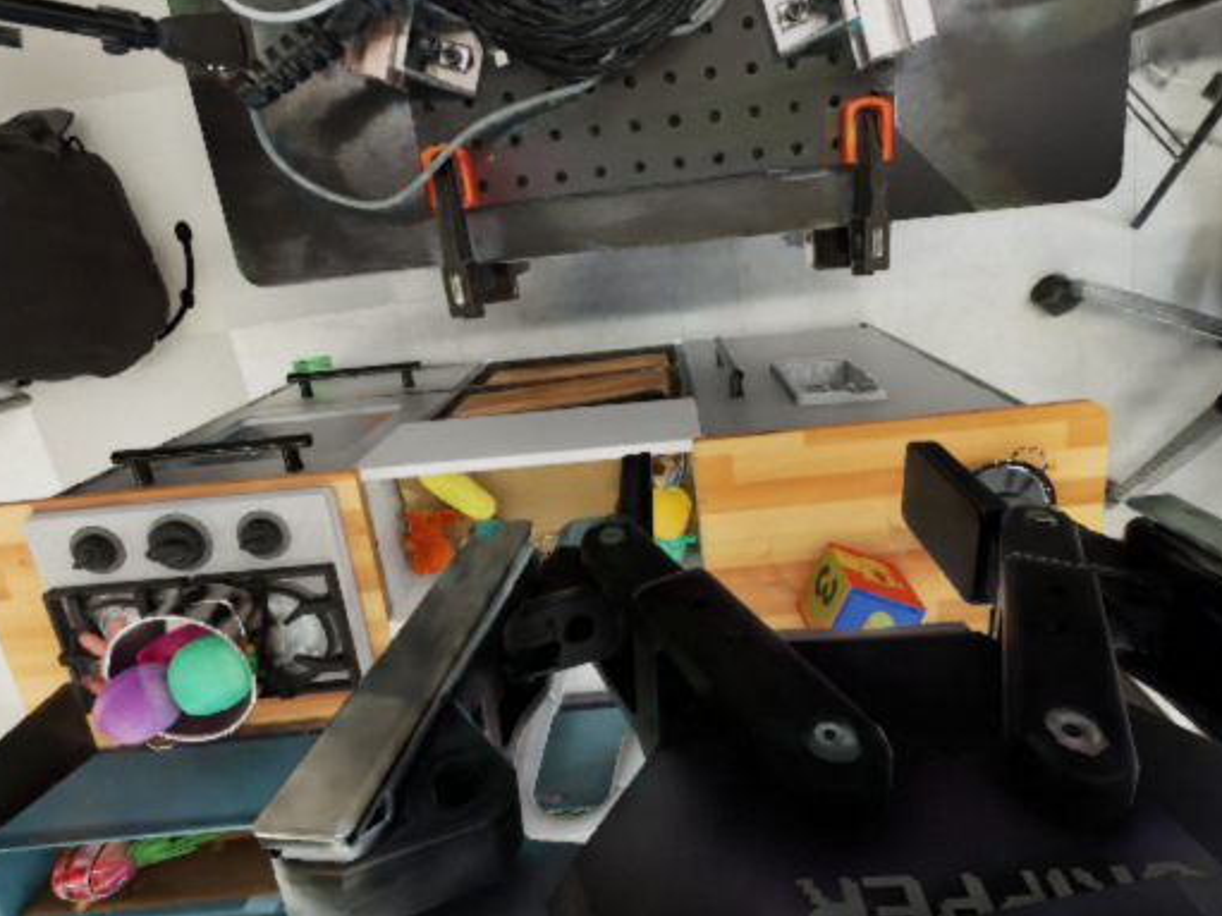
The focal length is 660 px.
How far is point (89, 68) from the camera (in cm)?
106.5
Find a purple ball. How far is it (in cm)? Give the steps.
Position in the image: (139, 694)
Edges: (120, 672), (152, 736)
Apparent span = √((152 − 120)² + (736 − 672)²) = 72 px
Actual span ≈ 6.0 cm
Distance from the camera = focal length × actual span / apparent span = 660 × 6.0 / 72 = 55.0 cm
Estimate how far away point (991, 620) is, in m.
0.126
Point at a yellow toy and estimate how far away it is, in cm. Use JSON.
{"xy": [469, 503], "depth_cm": 69.7}
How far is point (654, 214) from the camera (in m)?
0.445
